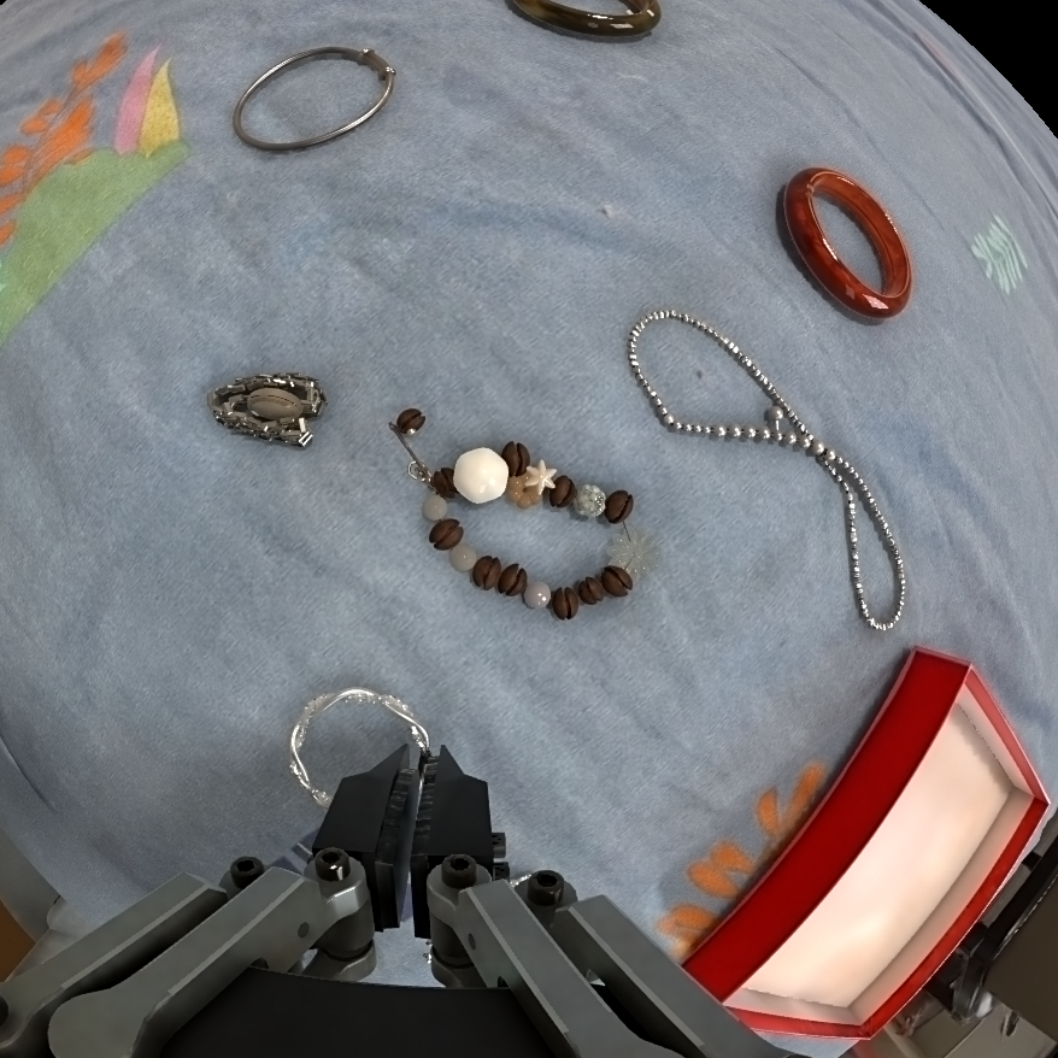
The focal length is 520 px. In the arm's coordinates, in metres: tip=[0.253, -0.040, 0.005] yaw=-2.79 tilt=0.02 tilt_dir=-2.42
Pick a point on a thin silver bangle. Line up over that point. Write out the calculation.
Thin silver bangle: pixel (371, 58)
Spot straight below the gripper: (430, 705)
Offset right in the image ~ -0.029 m
Offset up in the image ~ 0.273 m
Image right, in the arm's axes = (cos(yaw), sin(yaw)) = (cos(-2.79), sin(-2.79)) = (-0.939, -0.344)
Image up, in the arm's axes = (-sin(yaw), cos(yaw)) = (0.344, -0.939)
Move = offset right * image right + offset up * image up = -0.029 * (-0.939, -0.344) + 0.273 * (0.344, -0.939) = (0.121, -0.246) m
New position = tip + move = (0.253, -0.040) + (0.121, -0.246) = (0.374, -0.286) m
Length of the move = sqrt(0.121**2 + (-0.246)**2) = 0.274 m
Lined up before the move (within 0.02 m)? 0.274 >= 0.02, so no
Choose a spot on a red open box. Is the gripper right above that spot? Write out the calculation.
Red open box: pixel (968, 776)
Spot straight below the gripper: (430, 705)
Offset right in the image ~ 0.316 m
Offset up in the image ~ -0.073 m
Image right, in the arm's axes = (cos(yaw), sin(yaw)) = (cos(-2.79), sin(-2.79)) = (-0.939, -0.344)
Image up, in the arm's axes = (-sin(yaw), cos(yaw)) = (0.344, -0.939)
Move = offset right * image right + offset up * image up = 0.316 * (-0.939, -0.344) + (-0.073) * (0.344, -0.939) = (-0.322, -0.040) m
New position = tip + move = (0.253, -0.040) + (-0.322, -0.040) = (-0.069, -0.080) m
Length of the move = sqrt((-0.322)**2 + (-0.040)**2) = 0.324 m
Lined up (within 0.02 m)? 0.324 >= 0.02, so no
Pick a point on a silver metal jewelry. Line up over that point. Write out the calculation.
Silver metal jewelry: pixel (288, 406)
Spot straight below the gripper: (430, 705)
Offset right in the image ~ -0.048 m
Offset up in the image ~ 0.103 m
Image right, in the arm's axes = (cos(yaw), sin(yaw)) = (cos(-2.79), sin(-2.79)) = (-0.939, -0.344)
Image up, in the arm's axes = (-sin(yaw), cos(yaw)) = (0.344, -0.939)
Move = offset right * image right + offset up * image up = -0.048 * (-0.939, -0.344) + 0.103 * (0.344, -0.939) = (0.081, -0.080) m
New position = tip + move = (0.253, -0.040) + (0.081, -0.080) = (0.334, -0.120) m
Length of the move = sqrt(0.081**2 + (-0.080)**2) = 0.114 m
Lined up before the move (within 0.02 m)? 0.114 >= 0.02, so no
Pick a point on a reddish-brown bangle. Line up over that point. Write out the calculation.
Reddish-brown bangle: pixel (823, 181)
Spot straight below the gripper: (430, 705)
Offset right in the image ~ 0.171 m
Offset up in the image ~ 0.226 m
Image right, in the arm's axes = (cos(yaw), sin(yaw)) = (cos(-2.79), sin(-2.79)) = (-0.939, -0.344)
Image up, in the arm's axes = (-sin(yaw), cos(yaw)) = (0.344, -0.939)
Move = offset right * image right + offset up * image up = 0.171 * (-0.939, -0.344) + 0.226 * (0.344, -0.939) = (-0.083, -0.271) m
New position = tip + move = (0.253, -0.040) + (-0.083, -0.271) = (0.170, -0.311) m
Length of the move = sqrt((-0.083)**2 + (-0.271)**2) = 0.283 m
Lined up before the move (within 0.02 m)? 0.283 >= 0.02, so no
